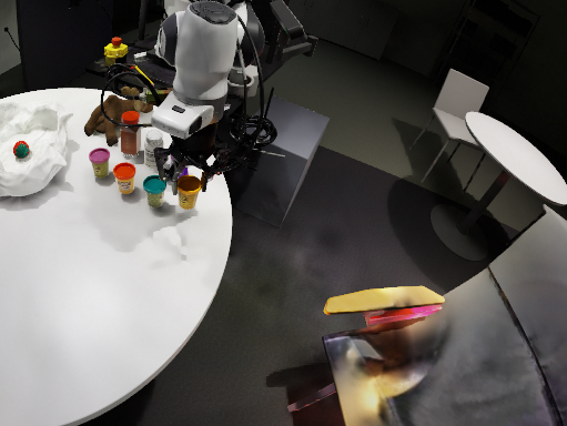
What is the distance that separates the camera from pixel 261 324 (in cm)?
134.1

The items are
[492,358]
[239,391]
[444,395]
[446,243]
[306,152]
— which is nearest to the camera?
[492,358]

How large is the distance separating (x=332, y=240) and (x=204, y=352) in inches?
35.20

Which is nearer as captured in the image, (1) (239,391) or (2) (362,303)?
(2) (362,303)

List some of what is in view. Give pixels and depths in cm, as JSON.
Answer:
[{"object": "white bag", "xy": [47, 115], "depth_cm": 70.8}, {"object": "stop button", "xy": [113, 54], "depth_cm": 98.4}, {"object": "armchair", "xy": [476, 344], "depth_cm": 84.0}, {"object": "spice jar", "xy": [133, 149], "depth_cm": 74.7}]

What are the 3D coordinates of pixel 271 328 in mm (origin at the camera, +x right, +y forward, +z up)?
(-51, 1338, -482)

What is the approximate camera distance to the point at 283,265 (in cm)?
157.5

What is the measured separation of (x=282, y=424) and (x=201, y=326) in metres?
0.495

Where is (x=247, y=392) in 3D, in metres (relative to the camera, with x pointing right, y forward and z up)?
(-0.133, 1.130, -0.671)

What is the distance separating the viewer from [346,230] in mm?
1848

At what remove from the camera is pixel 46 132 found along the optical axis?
0.727 metres

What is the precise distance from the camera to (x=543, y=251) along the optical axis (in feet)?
2.438

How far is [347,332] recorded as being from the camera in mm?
969

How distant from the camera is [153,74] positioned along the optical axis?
39.90 inches

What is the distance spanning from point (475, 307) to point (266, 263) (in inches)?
37.27

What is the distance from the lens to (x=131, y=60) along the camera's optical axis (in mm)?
1093

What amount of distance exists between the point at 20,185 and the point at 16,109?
0.312 m

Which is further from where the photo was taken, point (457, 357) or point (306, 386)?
point (306, 386)
